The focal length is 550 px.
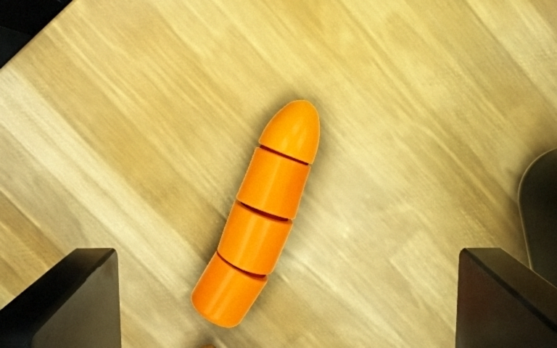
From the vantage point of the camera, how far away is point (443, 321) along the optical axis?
0.342 m

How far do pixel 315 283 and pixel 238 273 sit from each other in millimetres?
59

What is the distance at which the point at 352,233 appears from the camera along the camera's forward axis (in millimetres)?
330

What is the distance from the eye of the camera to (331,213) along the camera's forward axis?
32.8 centimetres

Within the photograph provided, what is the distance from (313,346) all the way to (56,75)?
0.220 meters

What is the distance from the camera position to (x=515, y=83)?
325 mm

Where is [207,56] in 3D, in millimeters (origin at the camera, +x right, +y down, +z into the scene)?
(-40, -67, 311)

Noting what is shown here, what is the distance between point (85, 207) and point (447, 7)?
0.240 metres

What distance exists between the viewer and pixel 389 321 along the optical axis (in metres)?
0.339

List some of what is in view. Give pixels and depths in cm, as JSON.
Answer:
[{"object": "orange carrot", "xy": [244, 245], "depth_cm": 29.3}]

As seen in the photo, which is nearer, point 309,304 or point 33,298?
point 33,298

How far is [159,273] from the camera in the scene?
326 mm

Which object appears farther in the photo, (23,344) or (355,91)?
(355,91)

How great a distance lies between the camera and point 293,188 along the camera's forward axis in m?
0.294

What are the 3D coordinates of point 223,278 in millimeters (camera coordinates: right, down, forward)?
(-30, 57, 296)

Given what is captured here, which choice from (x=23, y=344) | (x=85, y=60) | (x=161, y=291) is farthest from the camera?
(x=161, y=291)

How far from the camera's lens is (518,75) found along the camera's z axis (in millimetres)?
325

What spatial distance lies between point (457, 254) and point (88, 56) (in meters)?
0.247
